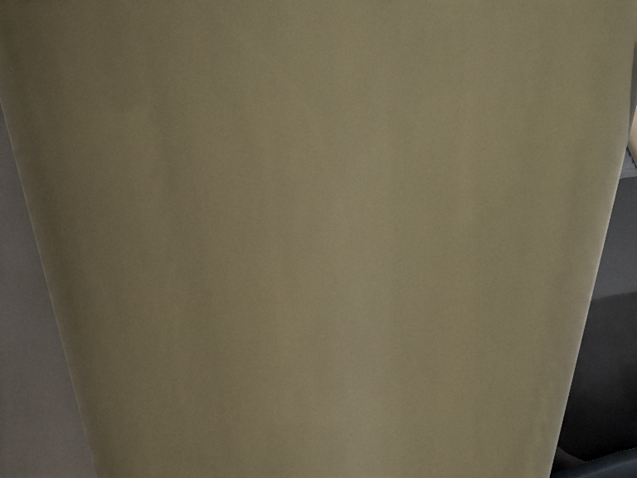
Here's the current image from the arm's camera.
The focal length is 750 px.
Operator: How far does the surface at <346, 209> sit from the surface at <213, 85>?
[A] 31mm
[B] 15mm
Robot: B
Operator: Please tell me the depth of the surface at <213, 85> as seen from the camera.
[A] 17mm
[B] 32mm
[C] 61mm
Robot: C
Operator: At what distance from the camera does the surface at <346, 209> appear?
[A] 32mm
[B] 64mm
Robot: B
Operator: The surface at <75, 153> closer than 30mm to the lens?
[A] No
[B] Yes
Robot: A
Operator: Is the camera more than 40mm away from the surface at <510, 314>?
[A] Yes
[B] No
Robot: A
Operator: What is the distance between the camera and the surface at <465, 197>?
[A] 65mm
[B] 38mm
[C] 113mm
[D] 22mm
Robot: A
